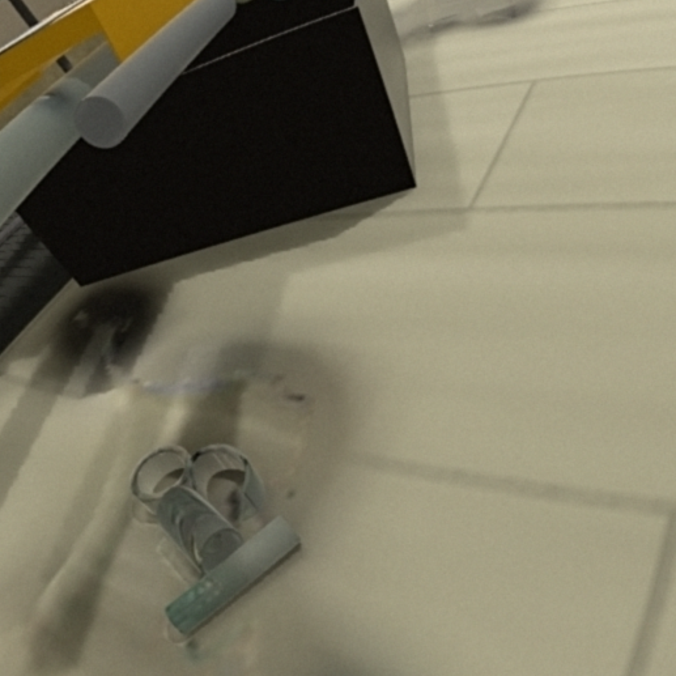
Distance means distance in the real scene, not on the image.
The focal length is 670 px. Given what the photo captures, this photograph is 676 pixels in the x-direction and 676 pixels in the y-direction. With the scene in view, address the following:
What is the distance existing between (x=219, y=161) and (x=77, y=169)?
4.64 inches

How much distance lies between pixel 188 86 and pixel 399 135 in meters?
0.15

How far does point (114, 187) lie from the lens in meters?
0.50

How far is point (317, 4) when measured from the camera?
0.68 m

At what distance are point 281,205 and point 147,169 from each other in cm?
10.8

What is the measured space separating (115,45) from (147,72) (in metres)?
0.05

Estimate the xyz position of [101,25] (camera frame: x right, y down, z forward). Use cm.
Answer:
(-15.4, -20.4, 38.8)

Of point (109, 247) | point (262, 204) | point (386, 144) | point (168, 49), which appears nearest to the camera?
point (168, 49)

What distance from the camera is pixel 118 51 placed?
40.2 cm

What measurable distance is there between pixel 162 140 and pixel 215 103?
0.05 meters

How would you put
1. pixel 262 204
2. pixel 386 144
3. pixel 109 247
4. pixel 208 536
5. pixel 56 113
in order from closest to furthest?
pixel 208 536 → pixel 56 113 → pixel 386 144 → pixel 262 204 → pixel 109 247

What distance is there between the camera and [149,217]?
1.709 ft

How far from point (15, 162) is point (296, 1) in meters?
0.46

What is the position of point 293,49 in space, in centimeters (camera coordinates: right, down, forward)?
(-2.8, -18.8, 41.0)

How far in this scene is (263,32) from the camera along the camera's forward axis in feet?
2.31

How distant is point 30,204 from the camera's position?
519 millimetres

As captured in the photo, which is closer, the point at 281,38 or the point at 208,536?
the point at 208,536

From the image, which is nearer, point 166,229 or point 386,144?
point 386,144

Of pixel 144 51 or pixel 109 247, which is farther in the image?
pixel 109 247

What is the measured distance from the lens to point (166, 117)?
1.486 feet

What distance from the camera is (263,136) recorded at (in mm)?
460

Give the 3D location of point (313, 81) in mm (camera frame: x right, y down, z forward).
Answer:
(-15, -171, 427)

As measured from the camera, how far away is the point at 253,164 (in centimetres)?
47.8
